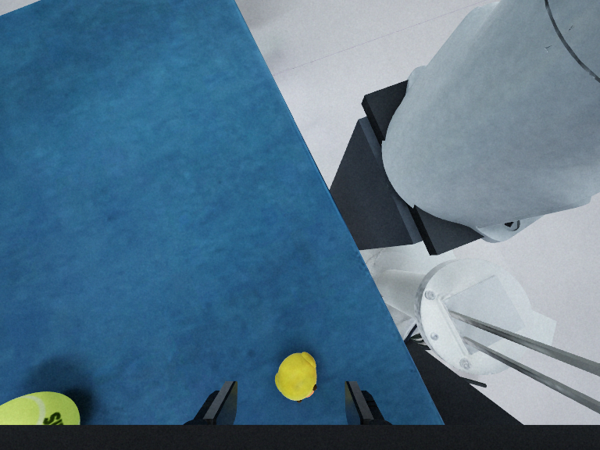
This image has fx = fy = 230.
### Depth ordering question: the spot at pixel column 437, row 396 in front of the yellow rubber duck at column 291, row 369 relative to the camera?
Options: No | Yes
No

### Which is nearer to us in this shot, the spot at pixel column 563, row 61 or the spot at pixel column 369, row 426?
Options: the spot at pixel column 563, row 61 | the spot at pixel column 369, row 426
the spot at pixel column 369, row 426

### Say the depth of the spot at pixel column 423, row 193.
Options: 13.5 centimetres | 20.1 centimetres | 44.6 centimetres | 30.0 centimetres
20.1 centimetres

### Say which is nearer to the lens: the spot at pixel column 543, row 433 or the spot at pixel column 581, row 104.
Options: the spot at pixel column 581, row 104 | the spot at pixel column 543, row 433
the spot at pixel column 543, row 433

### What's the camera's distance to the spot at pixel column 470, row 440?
1.4 centimetres

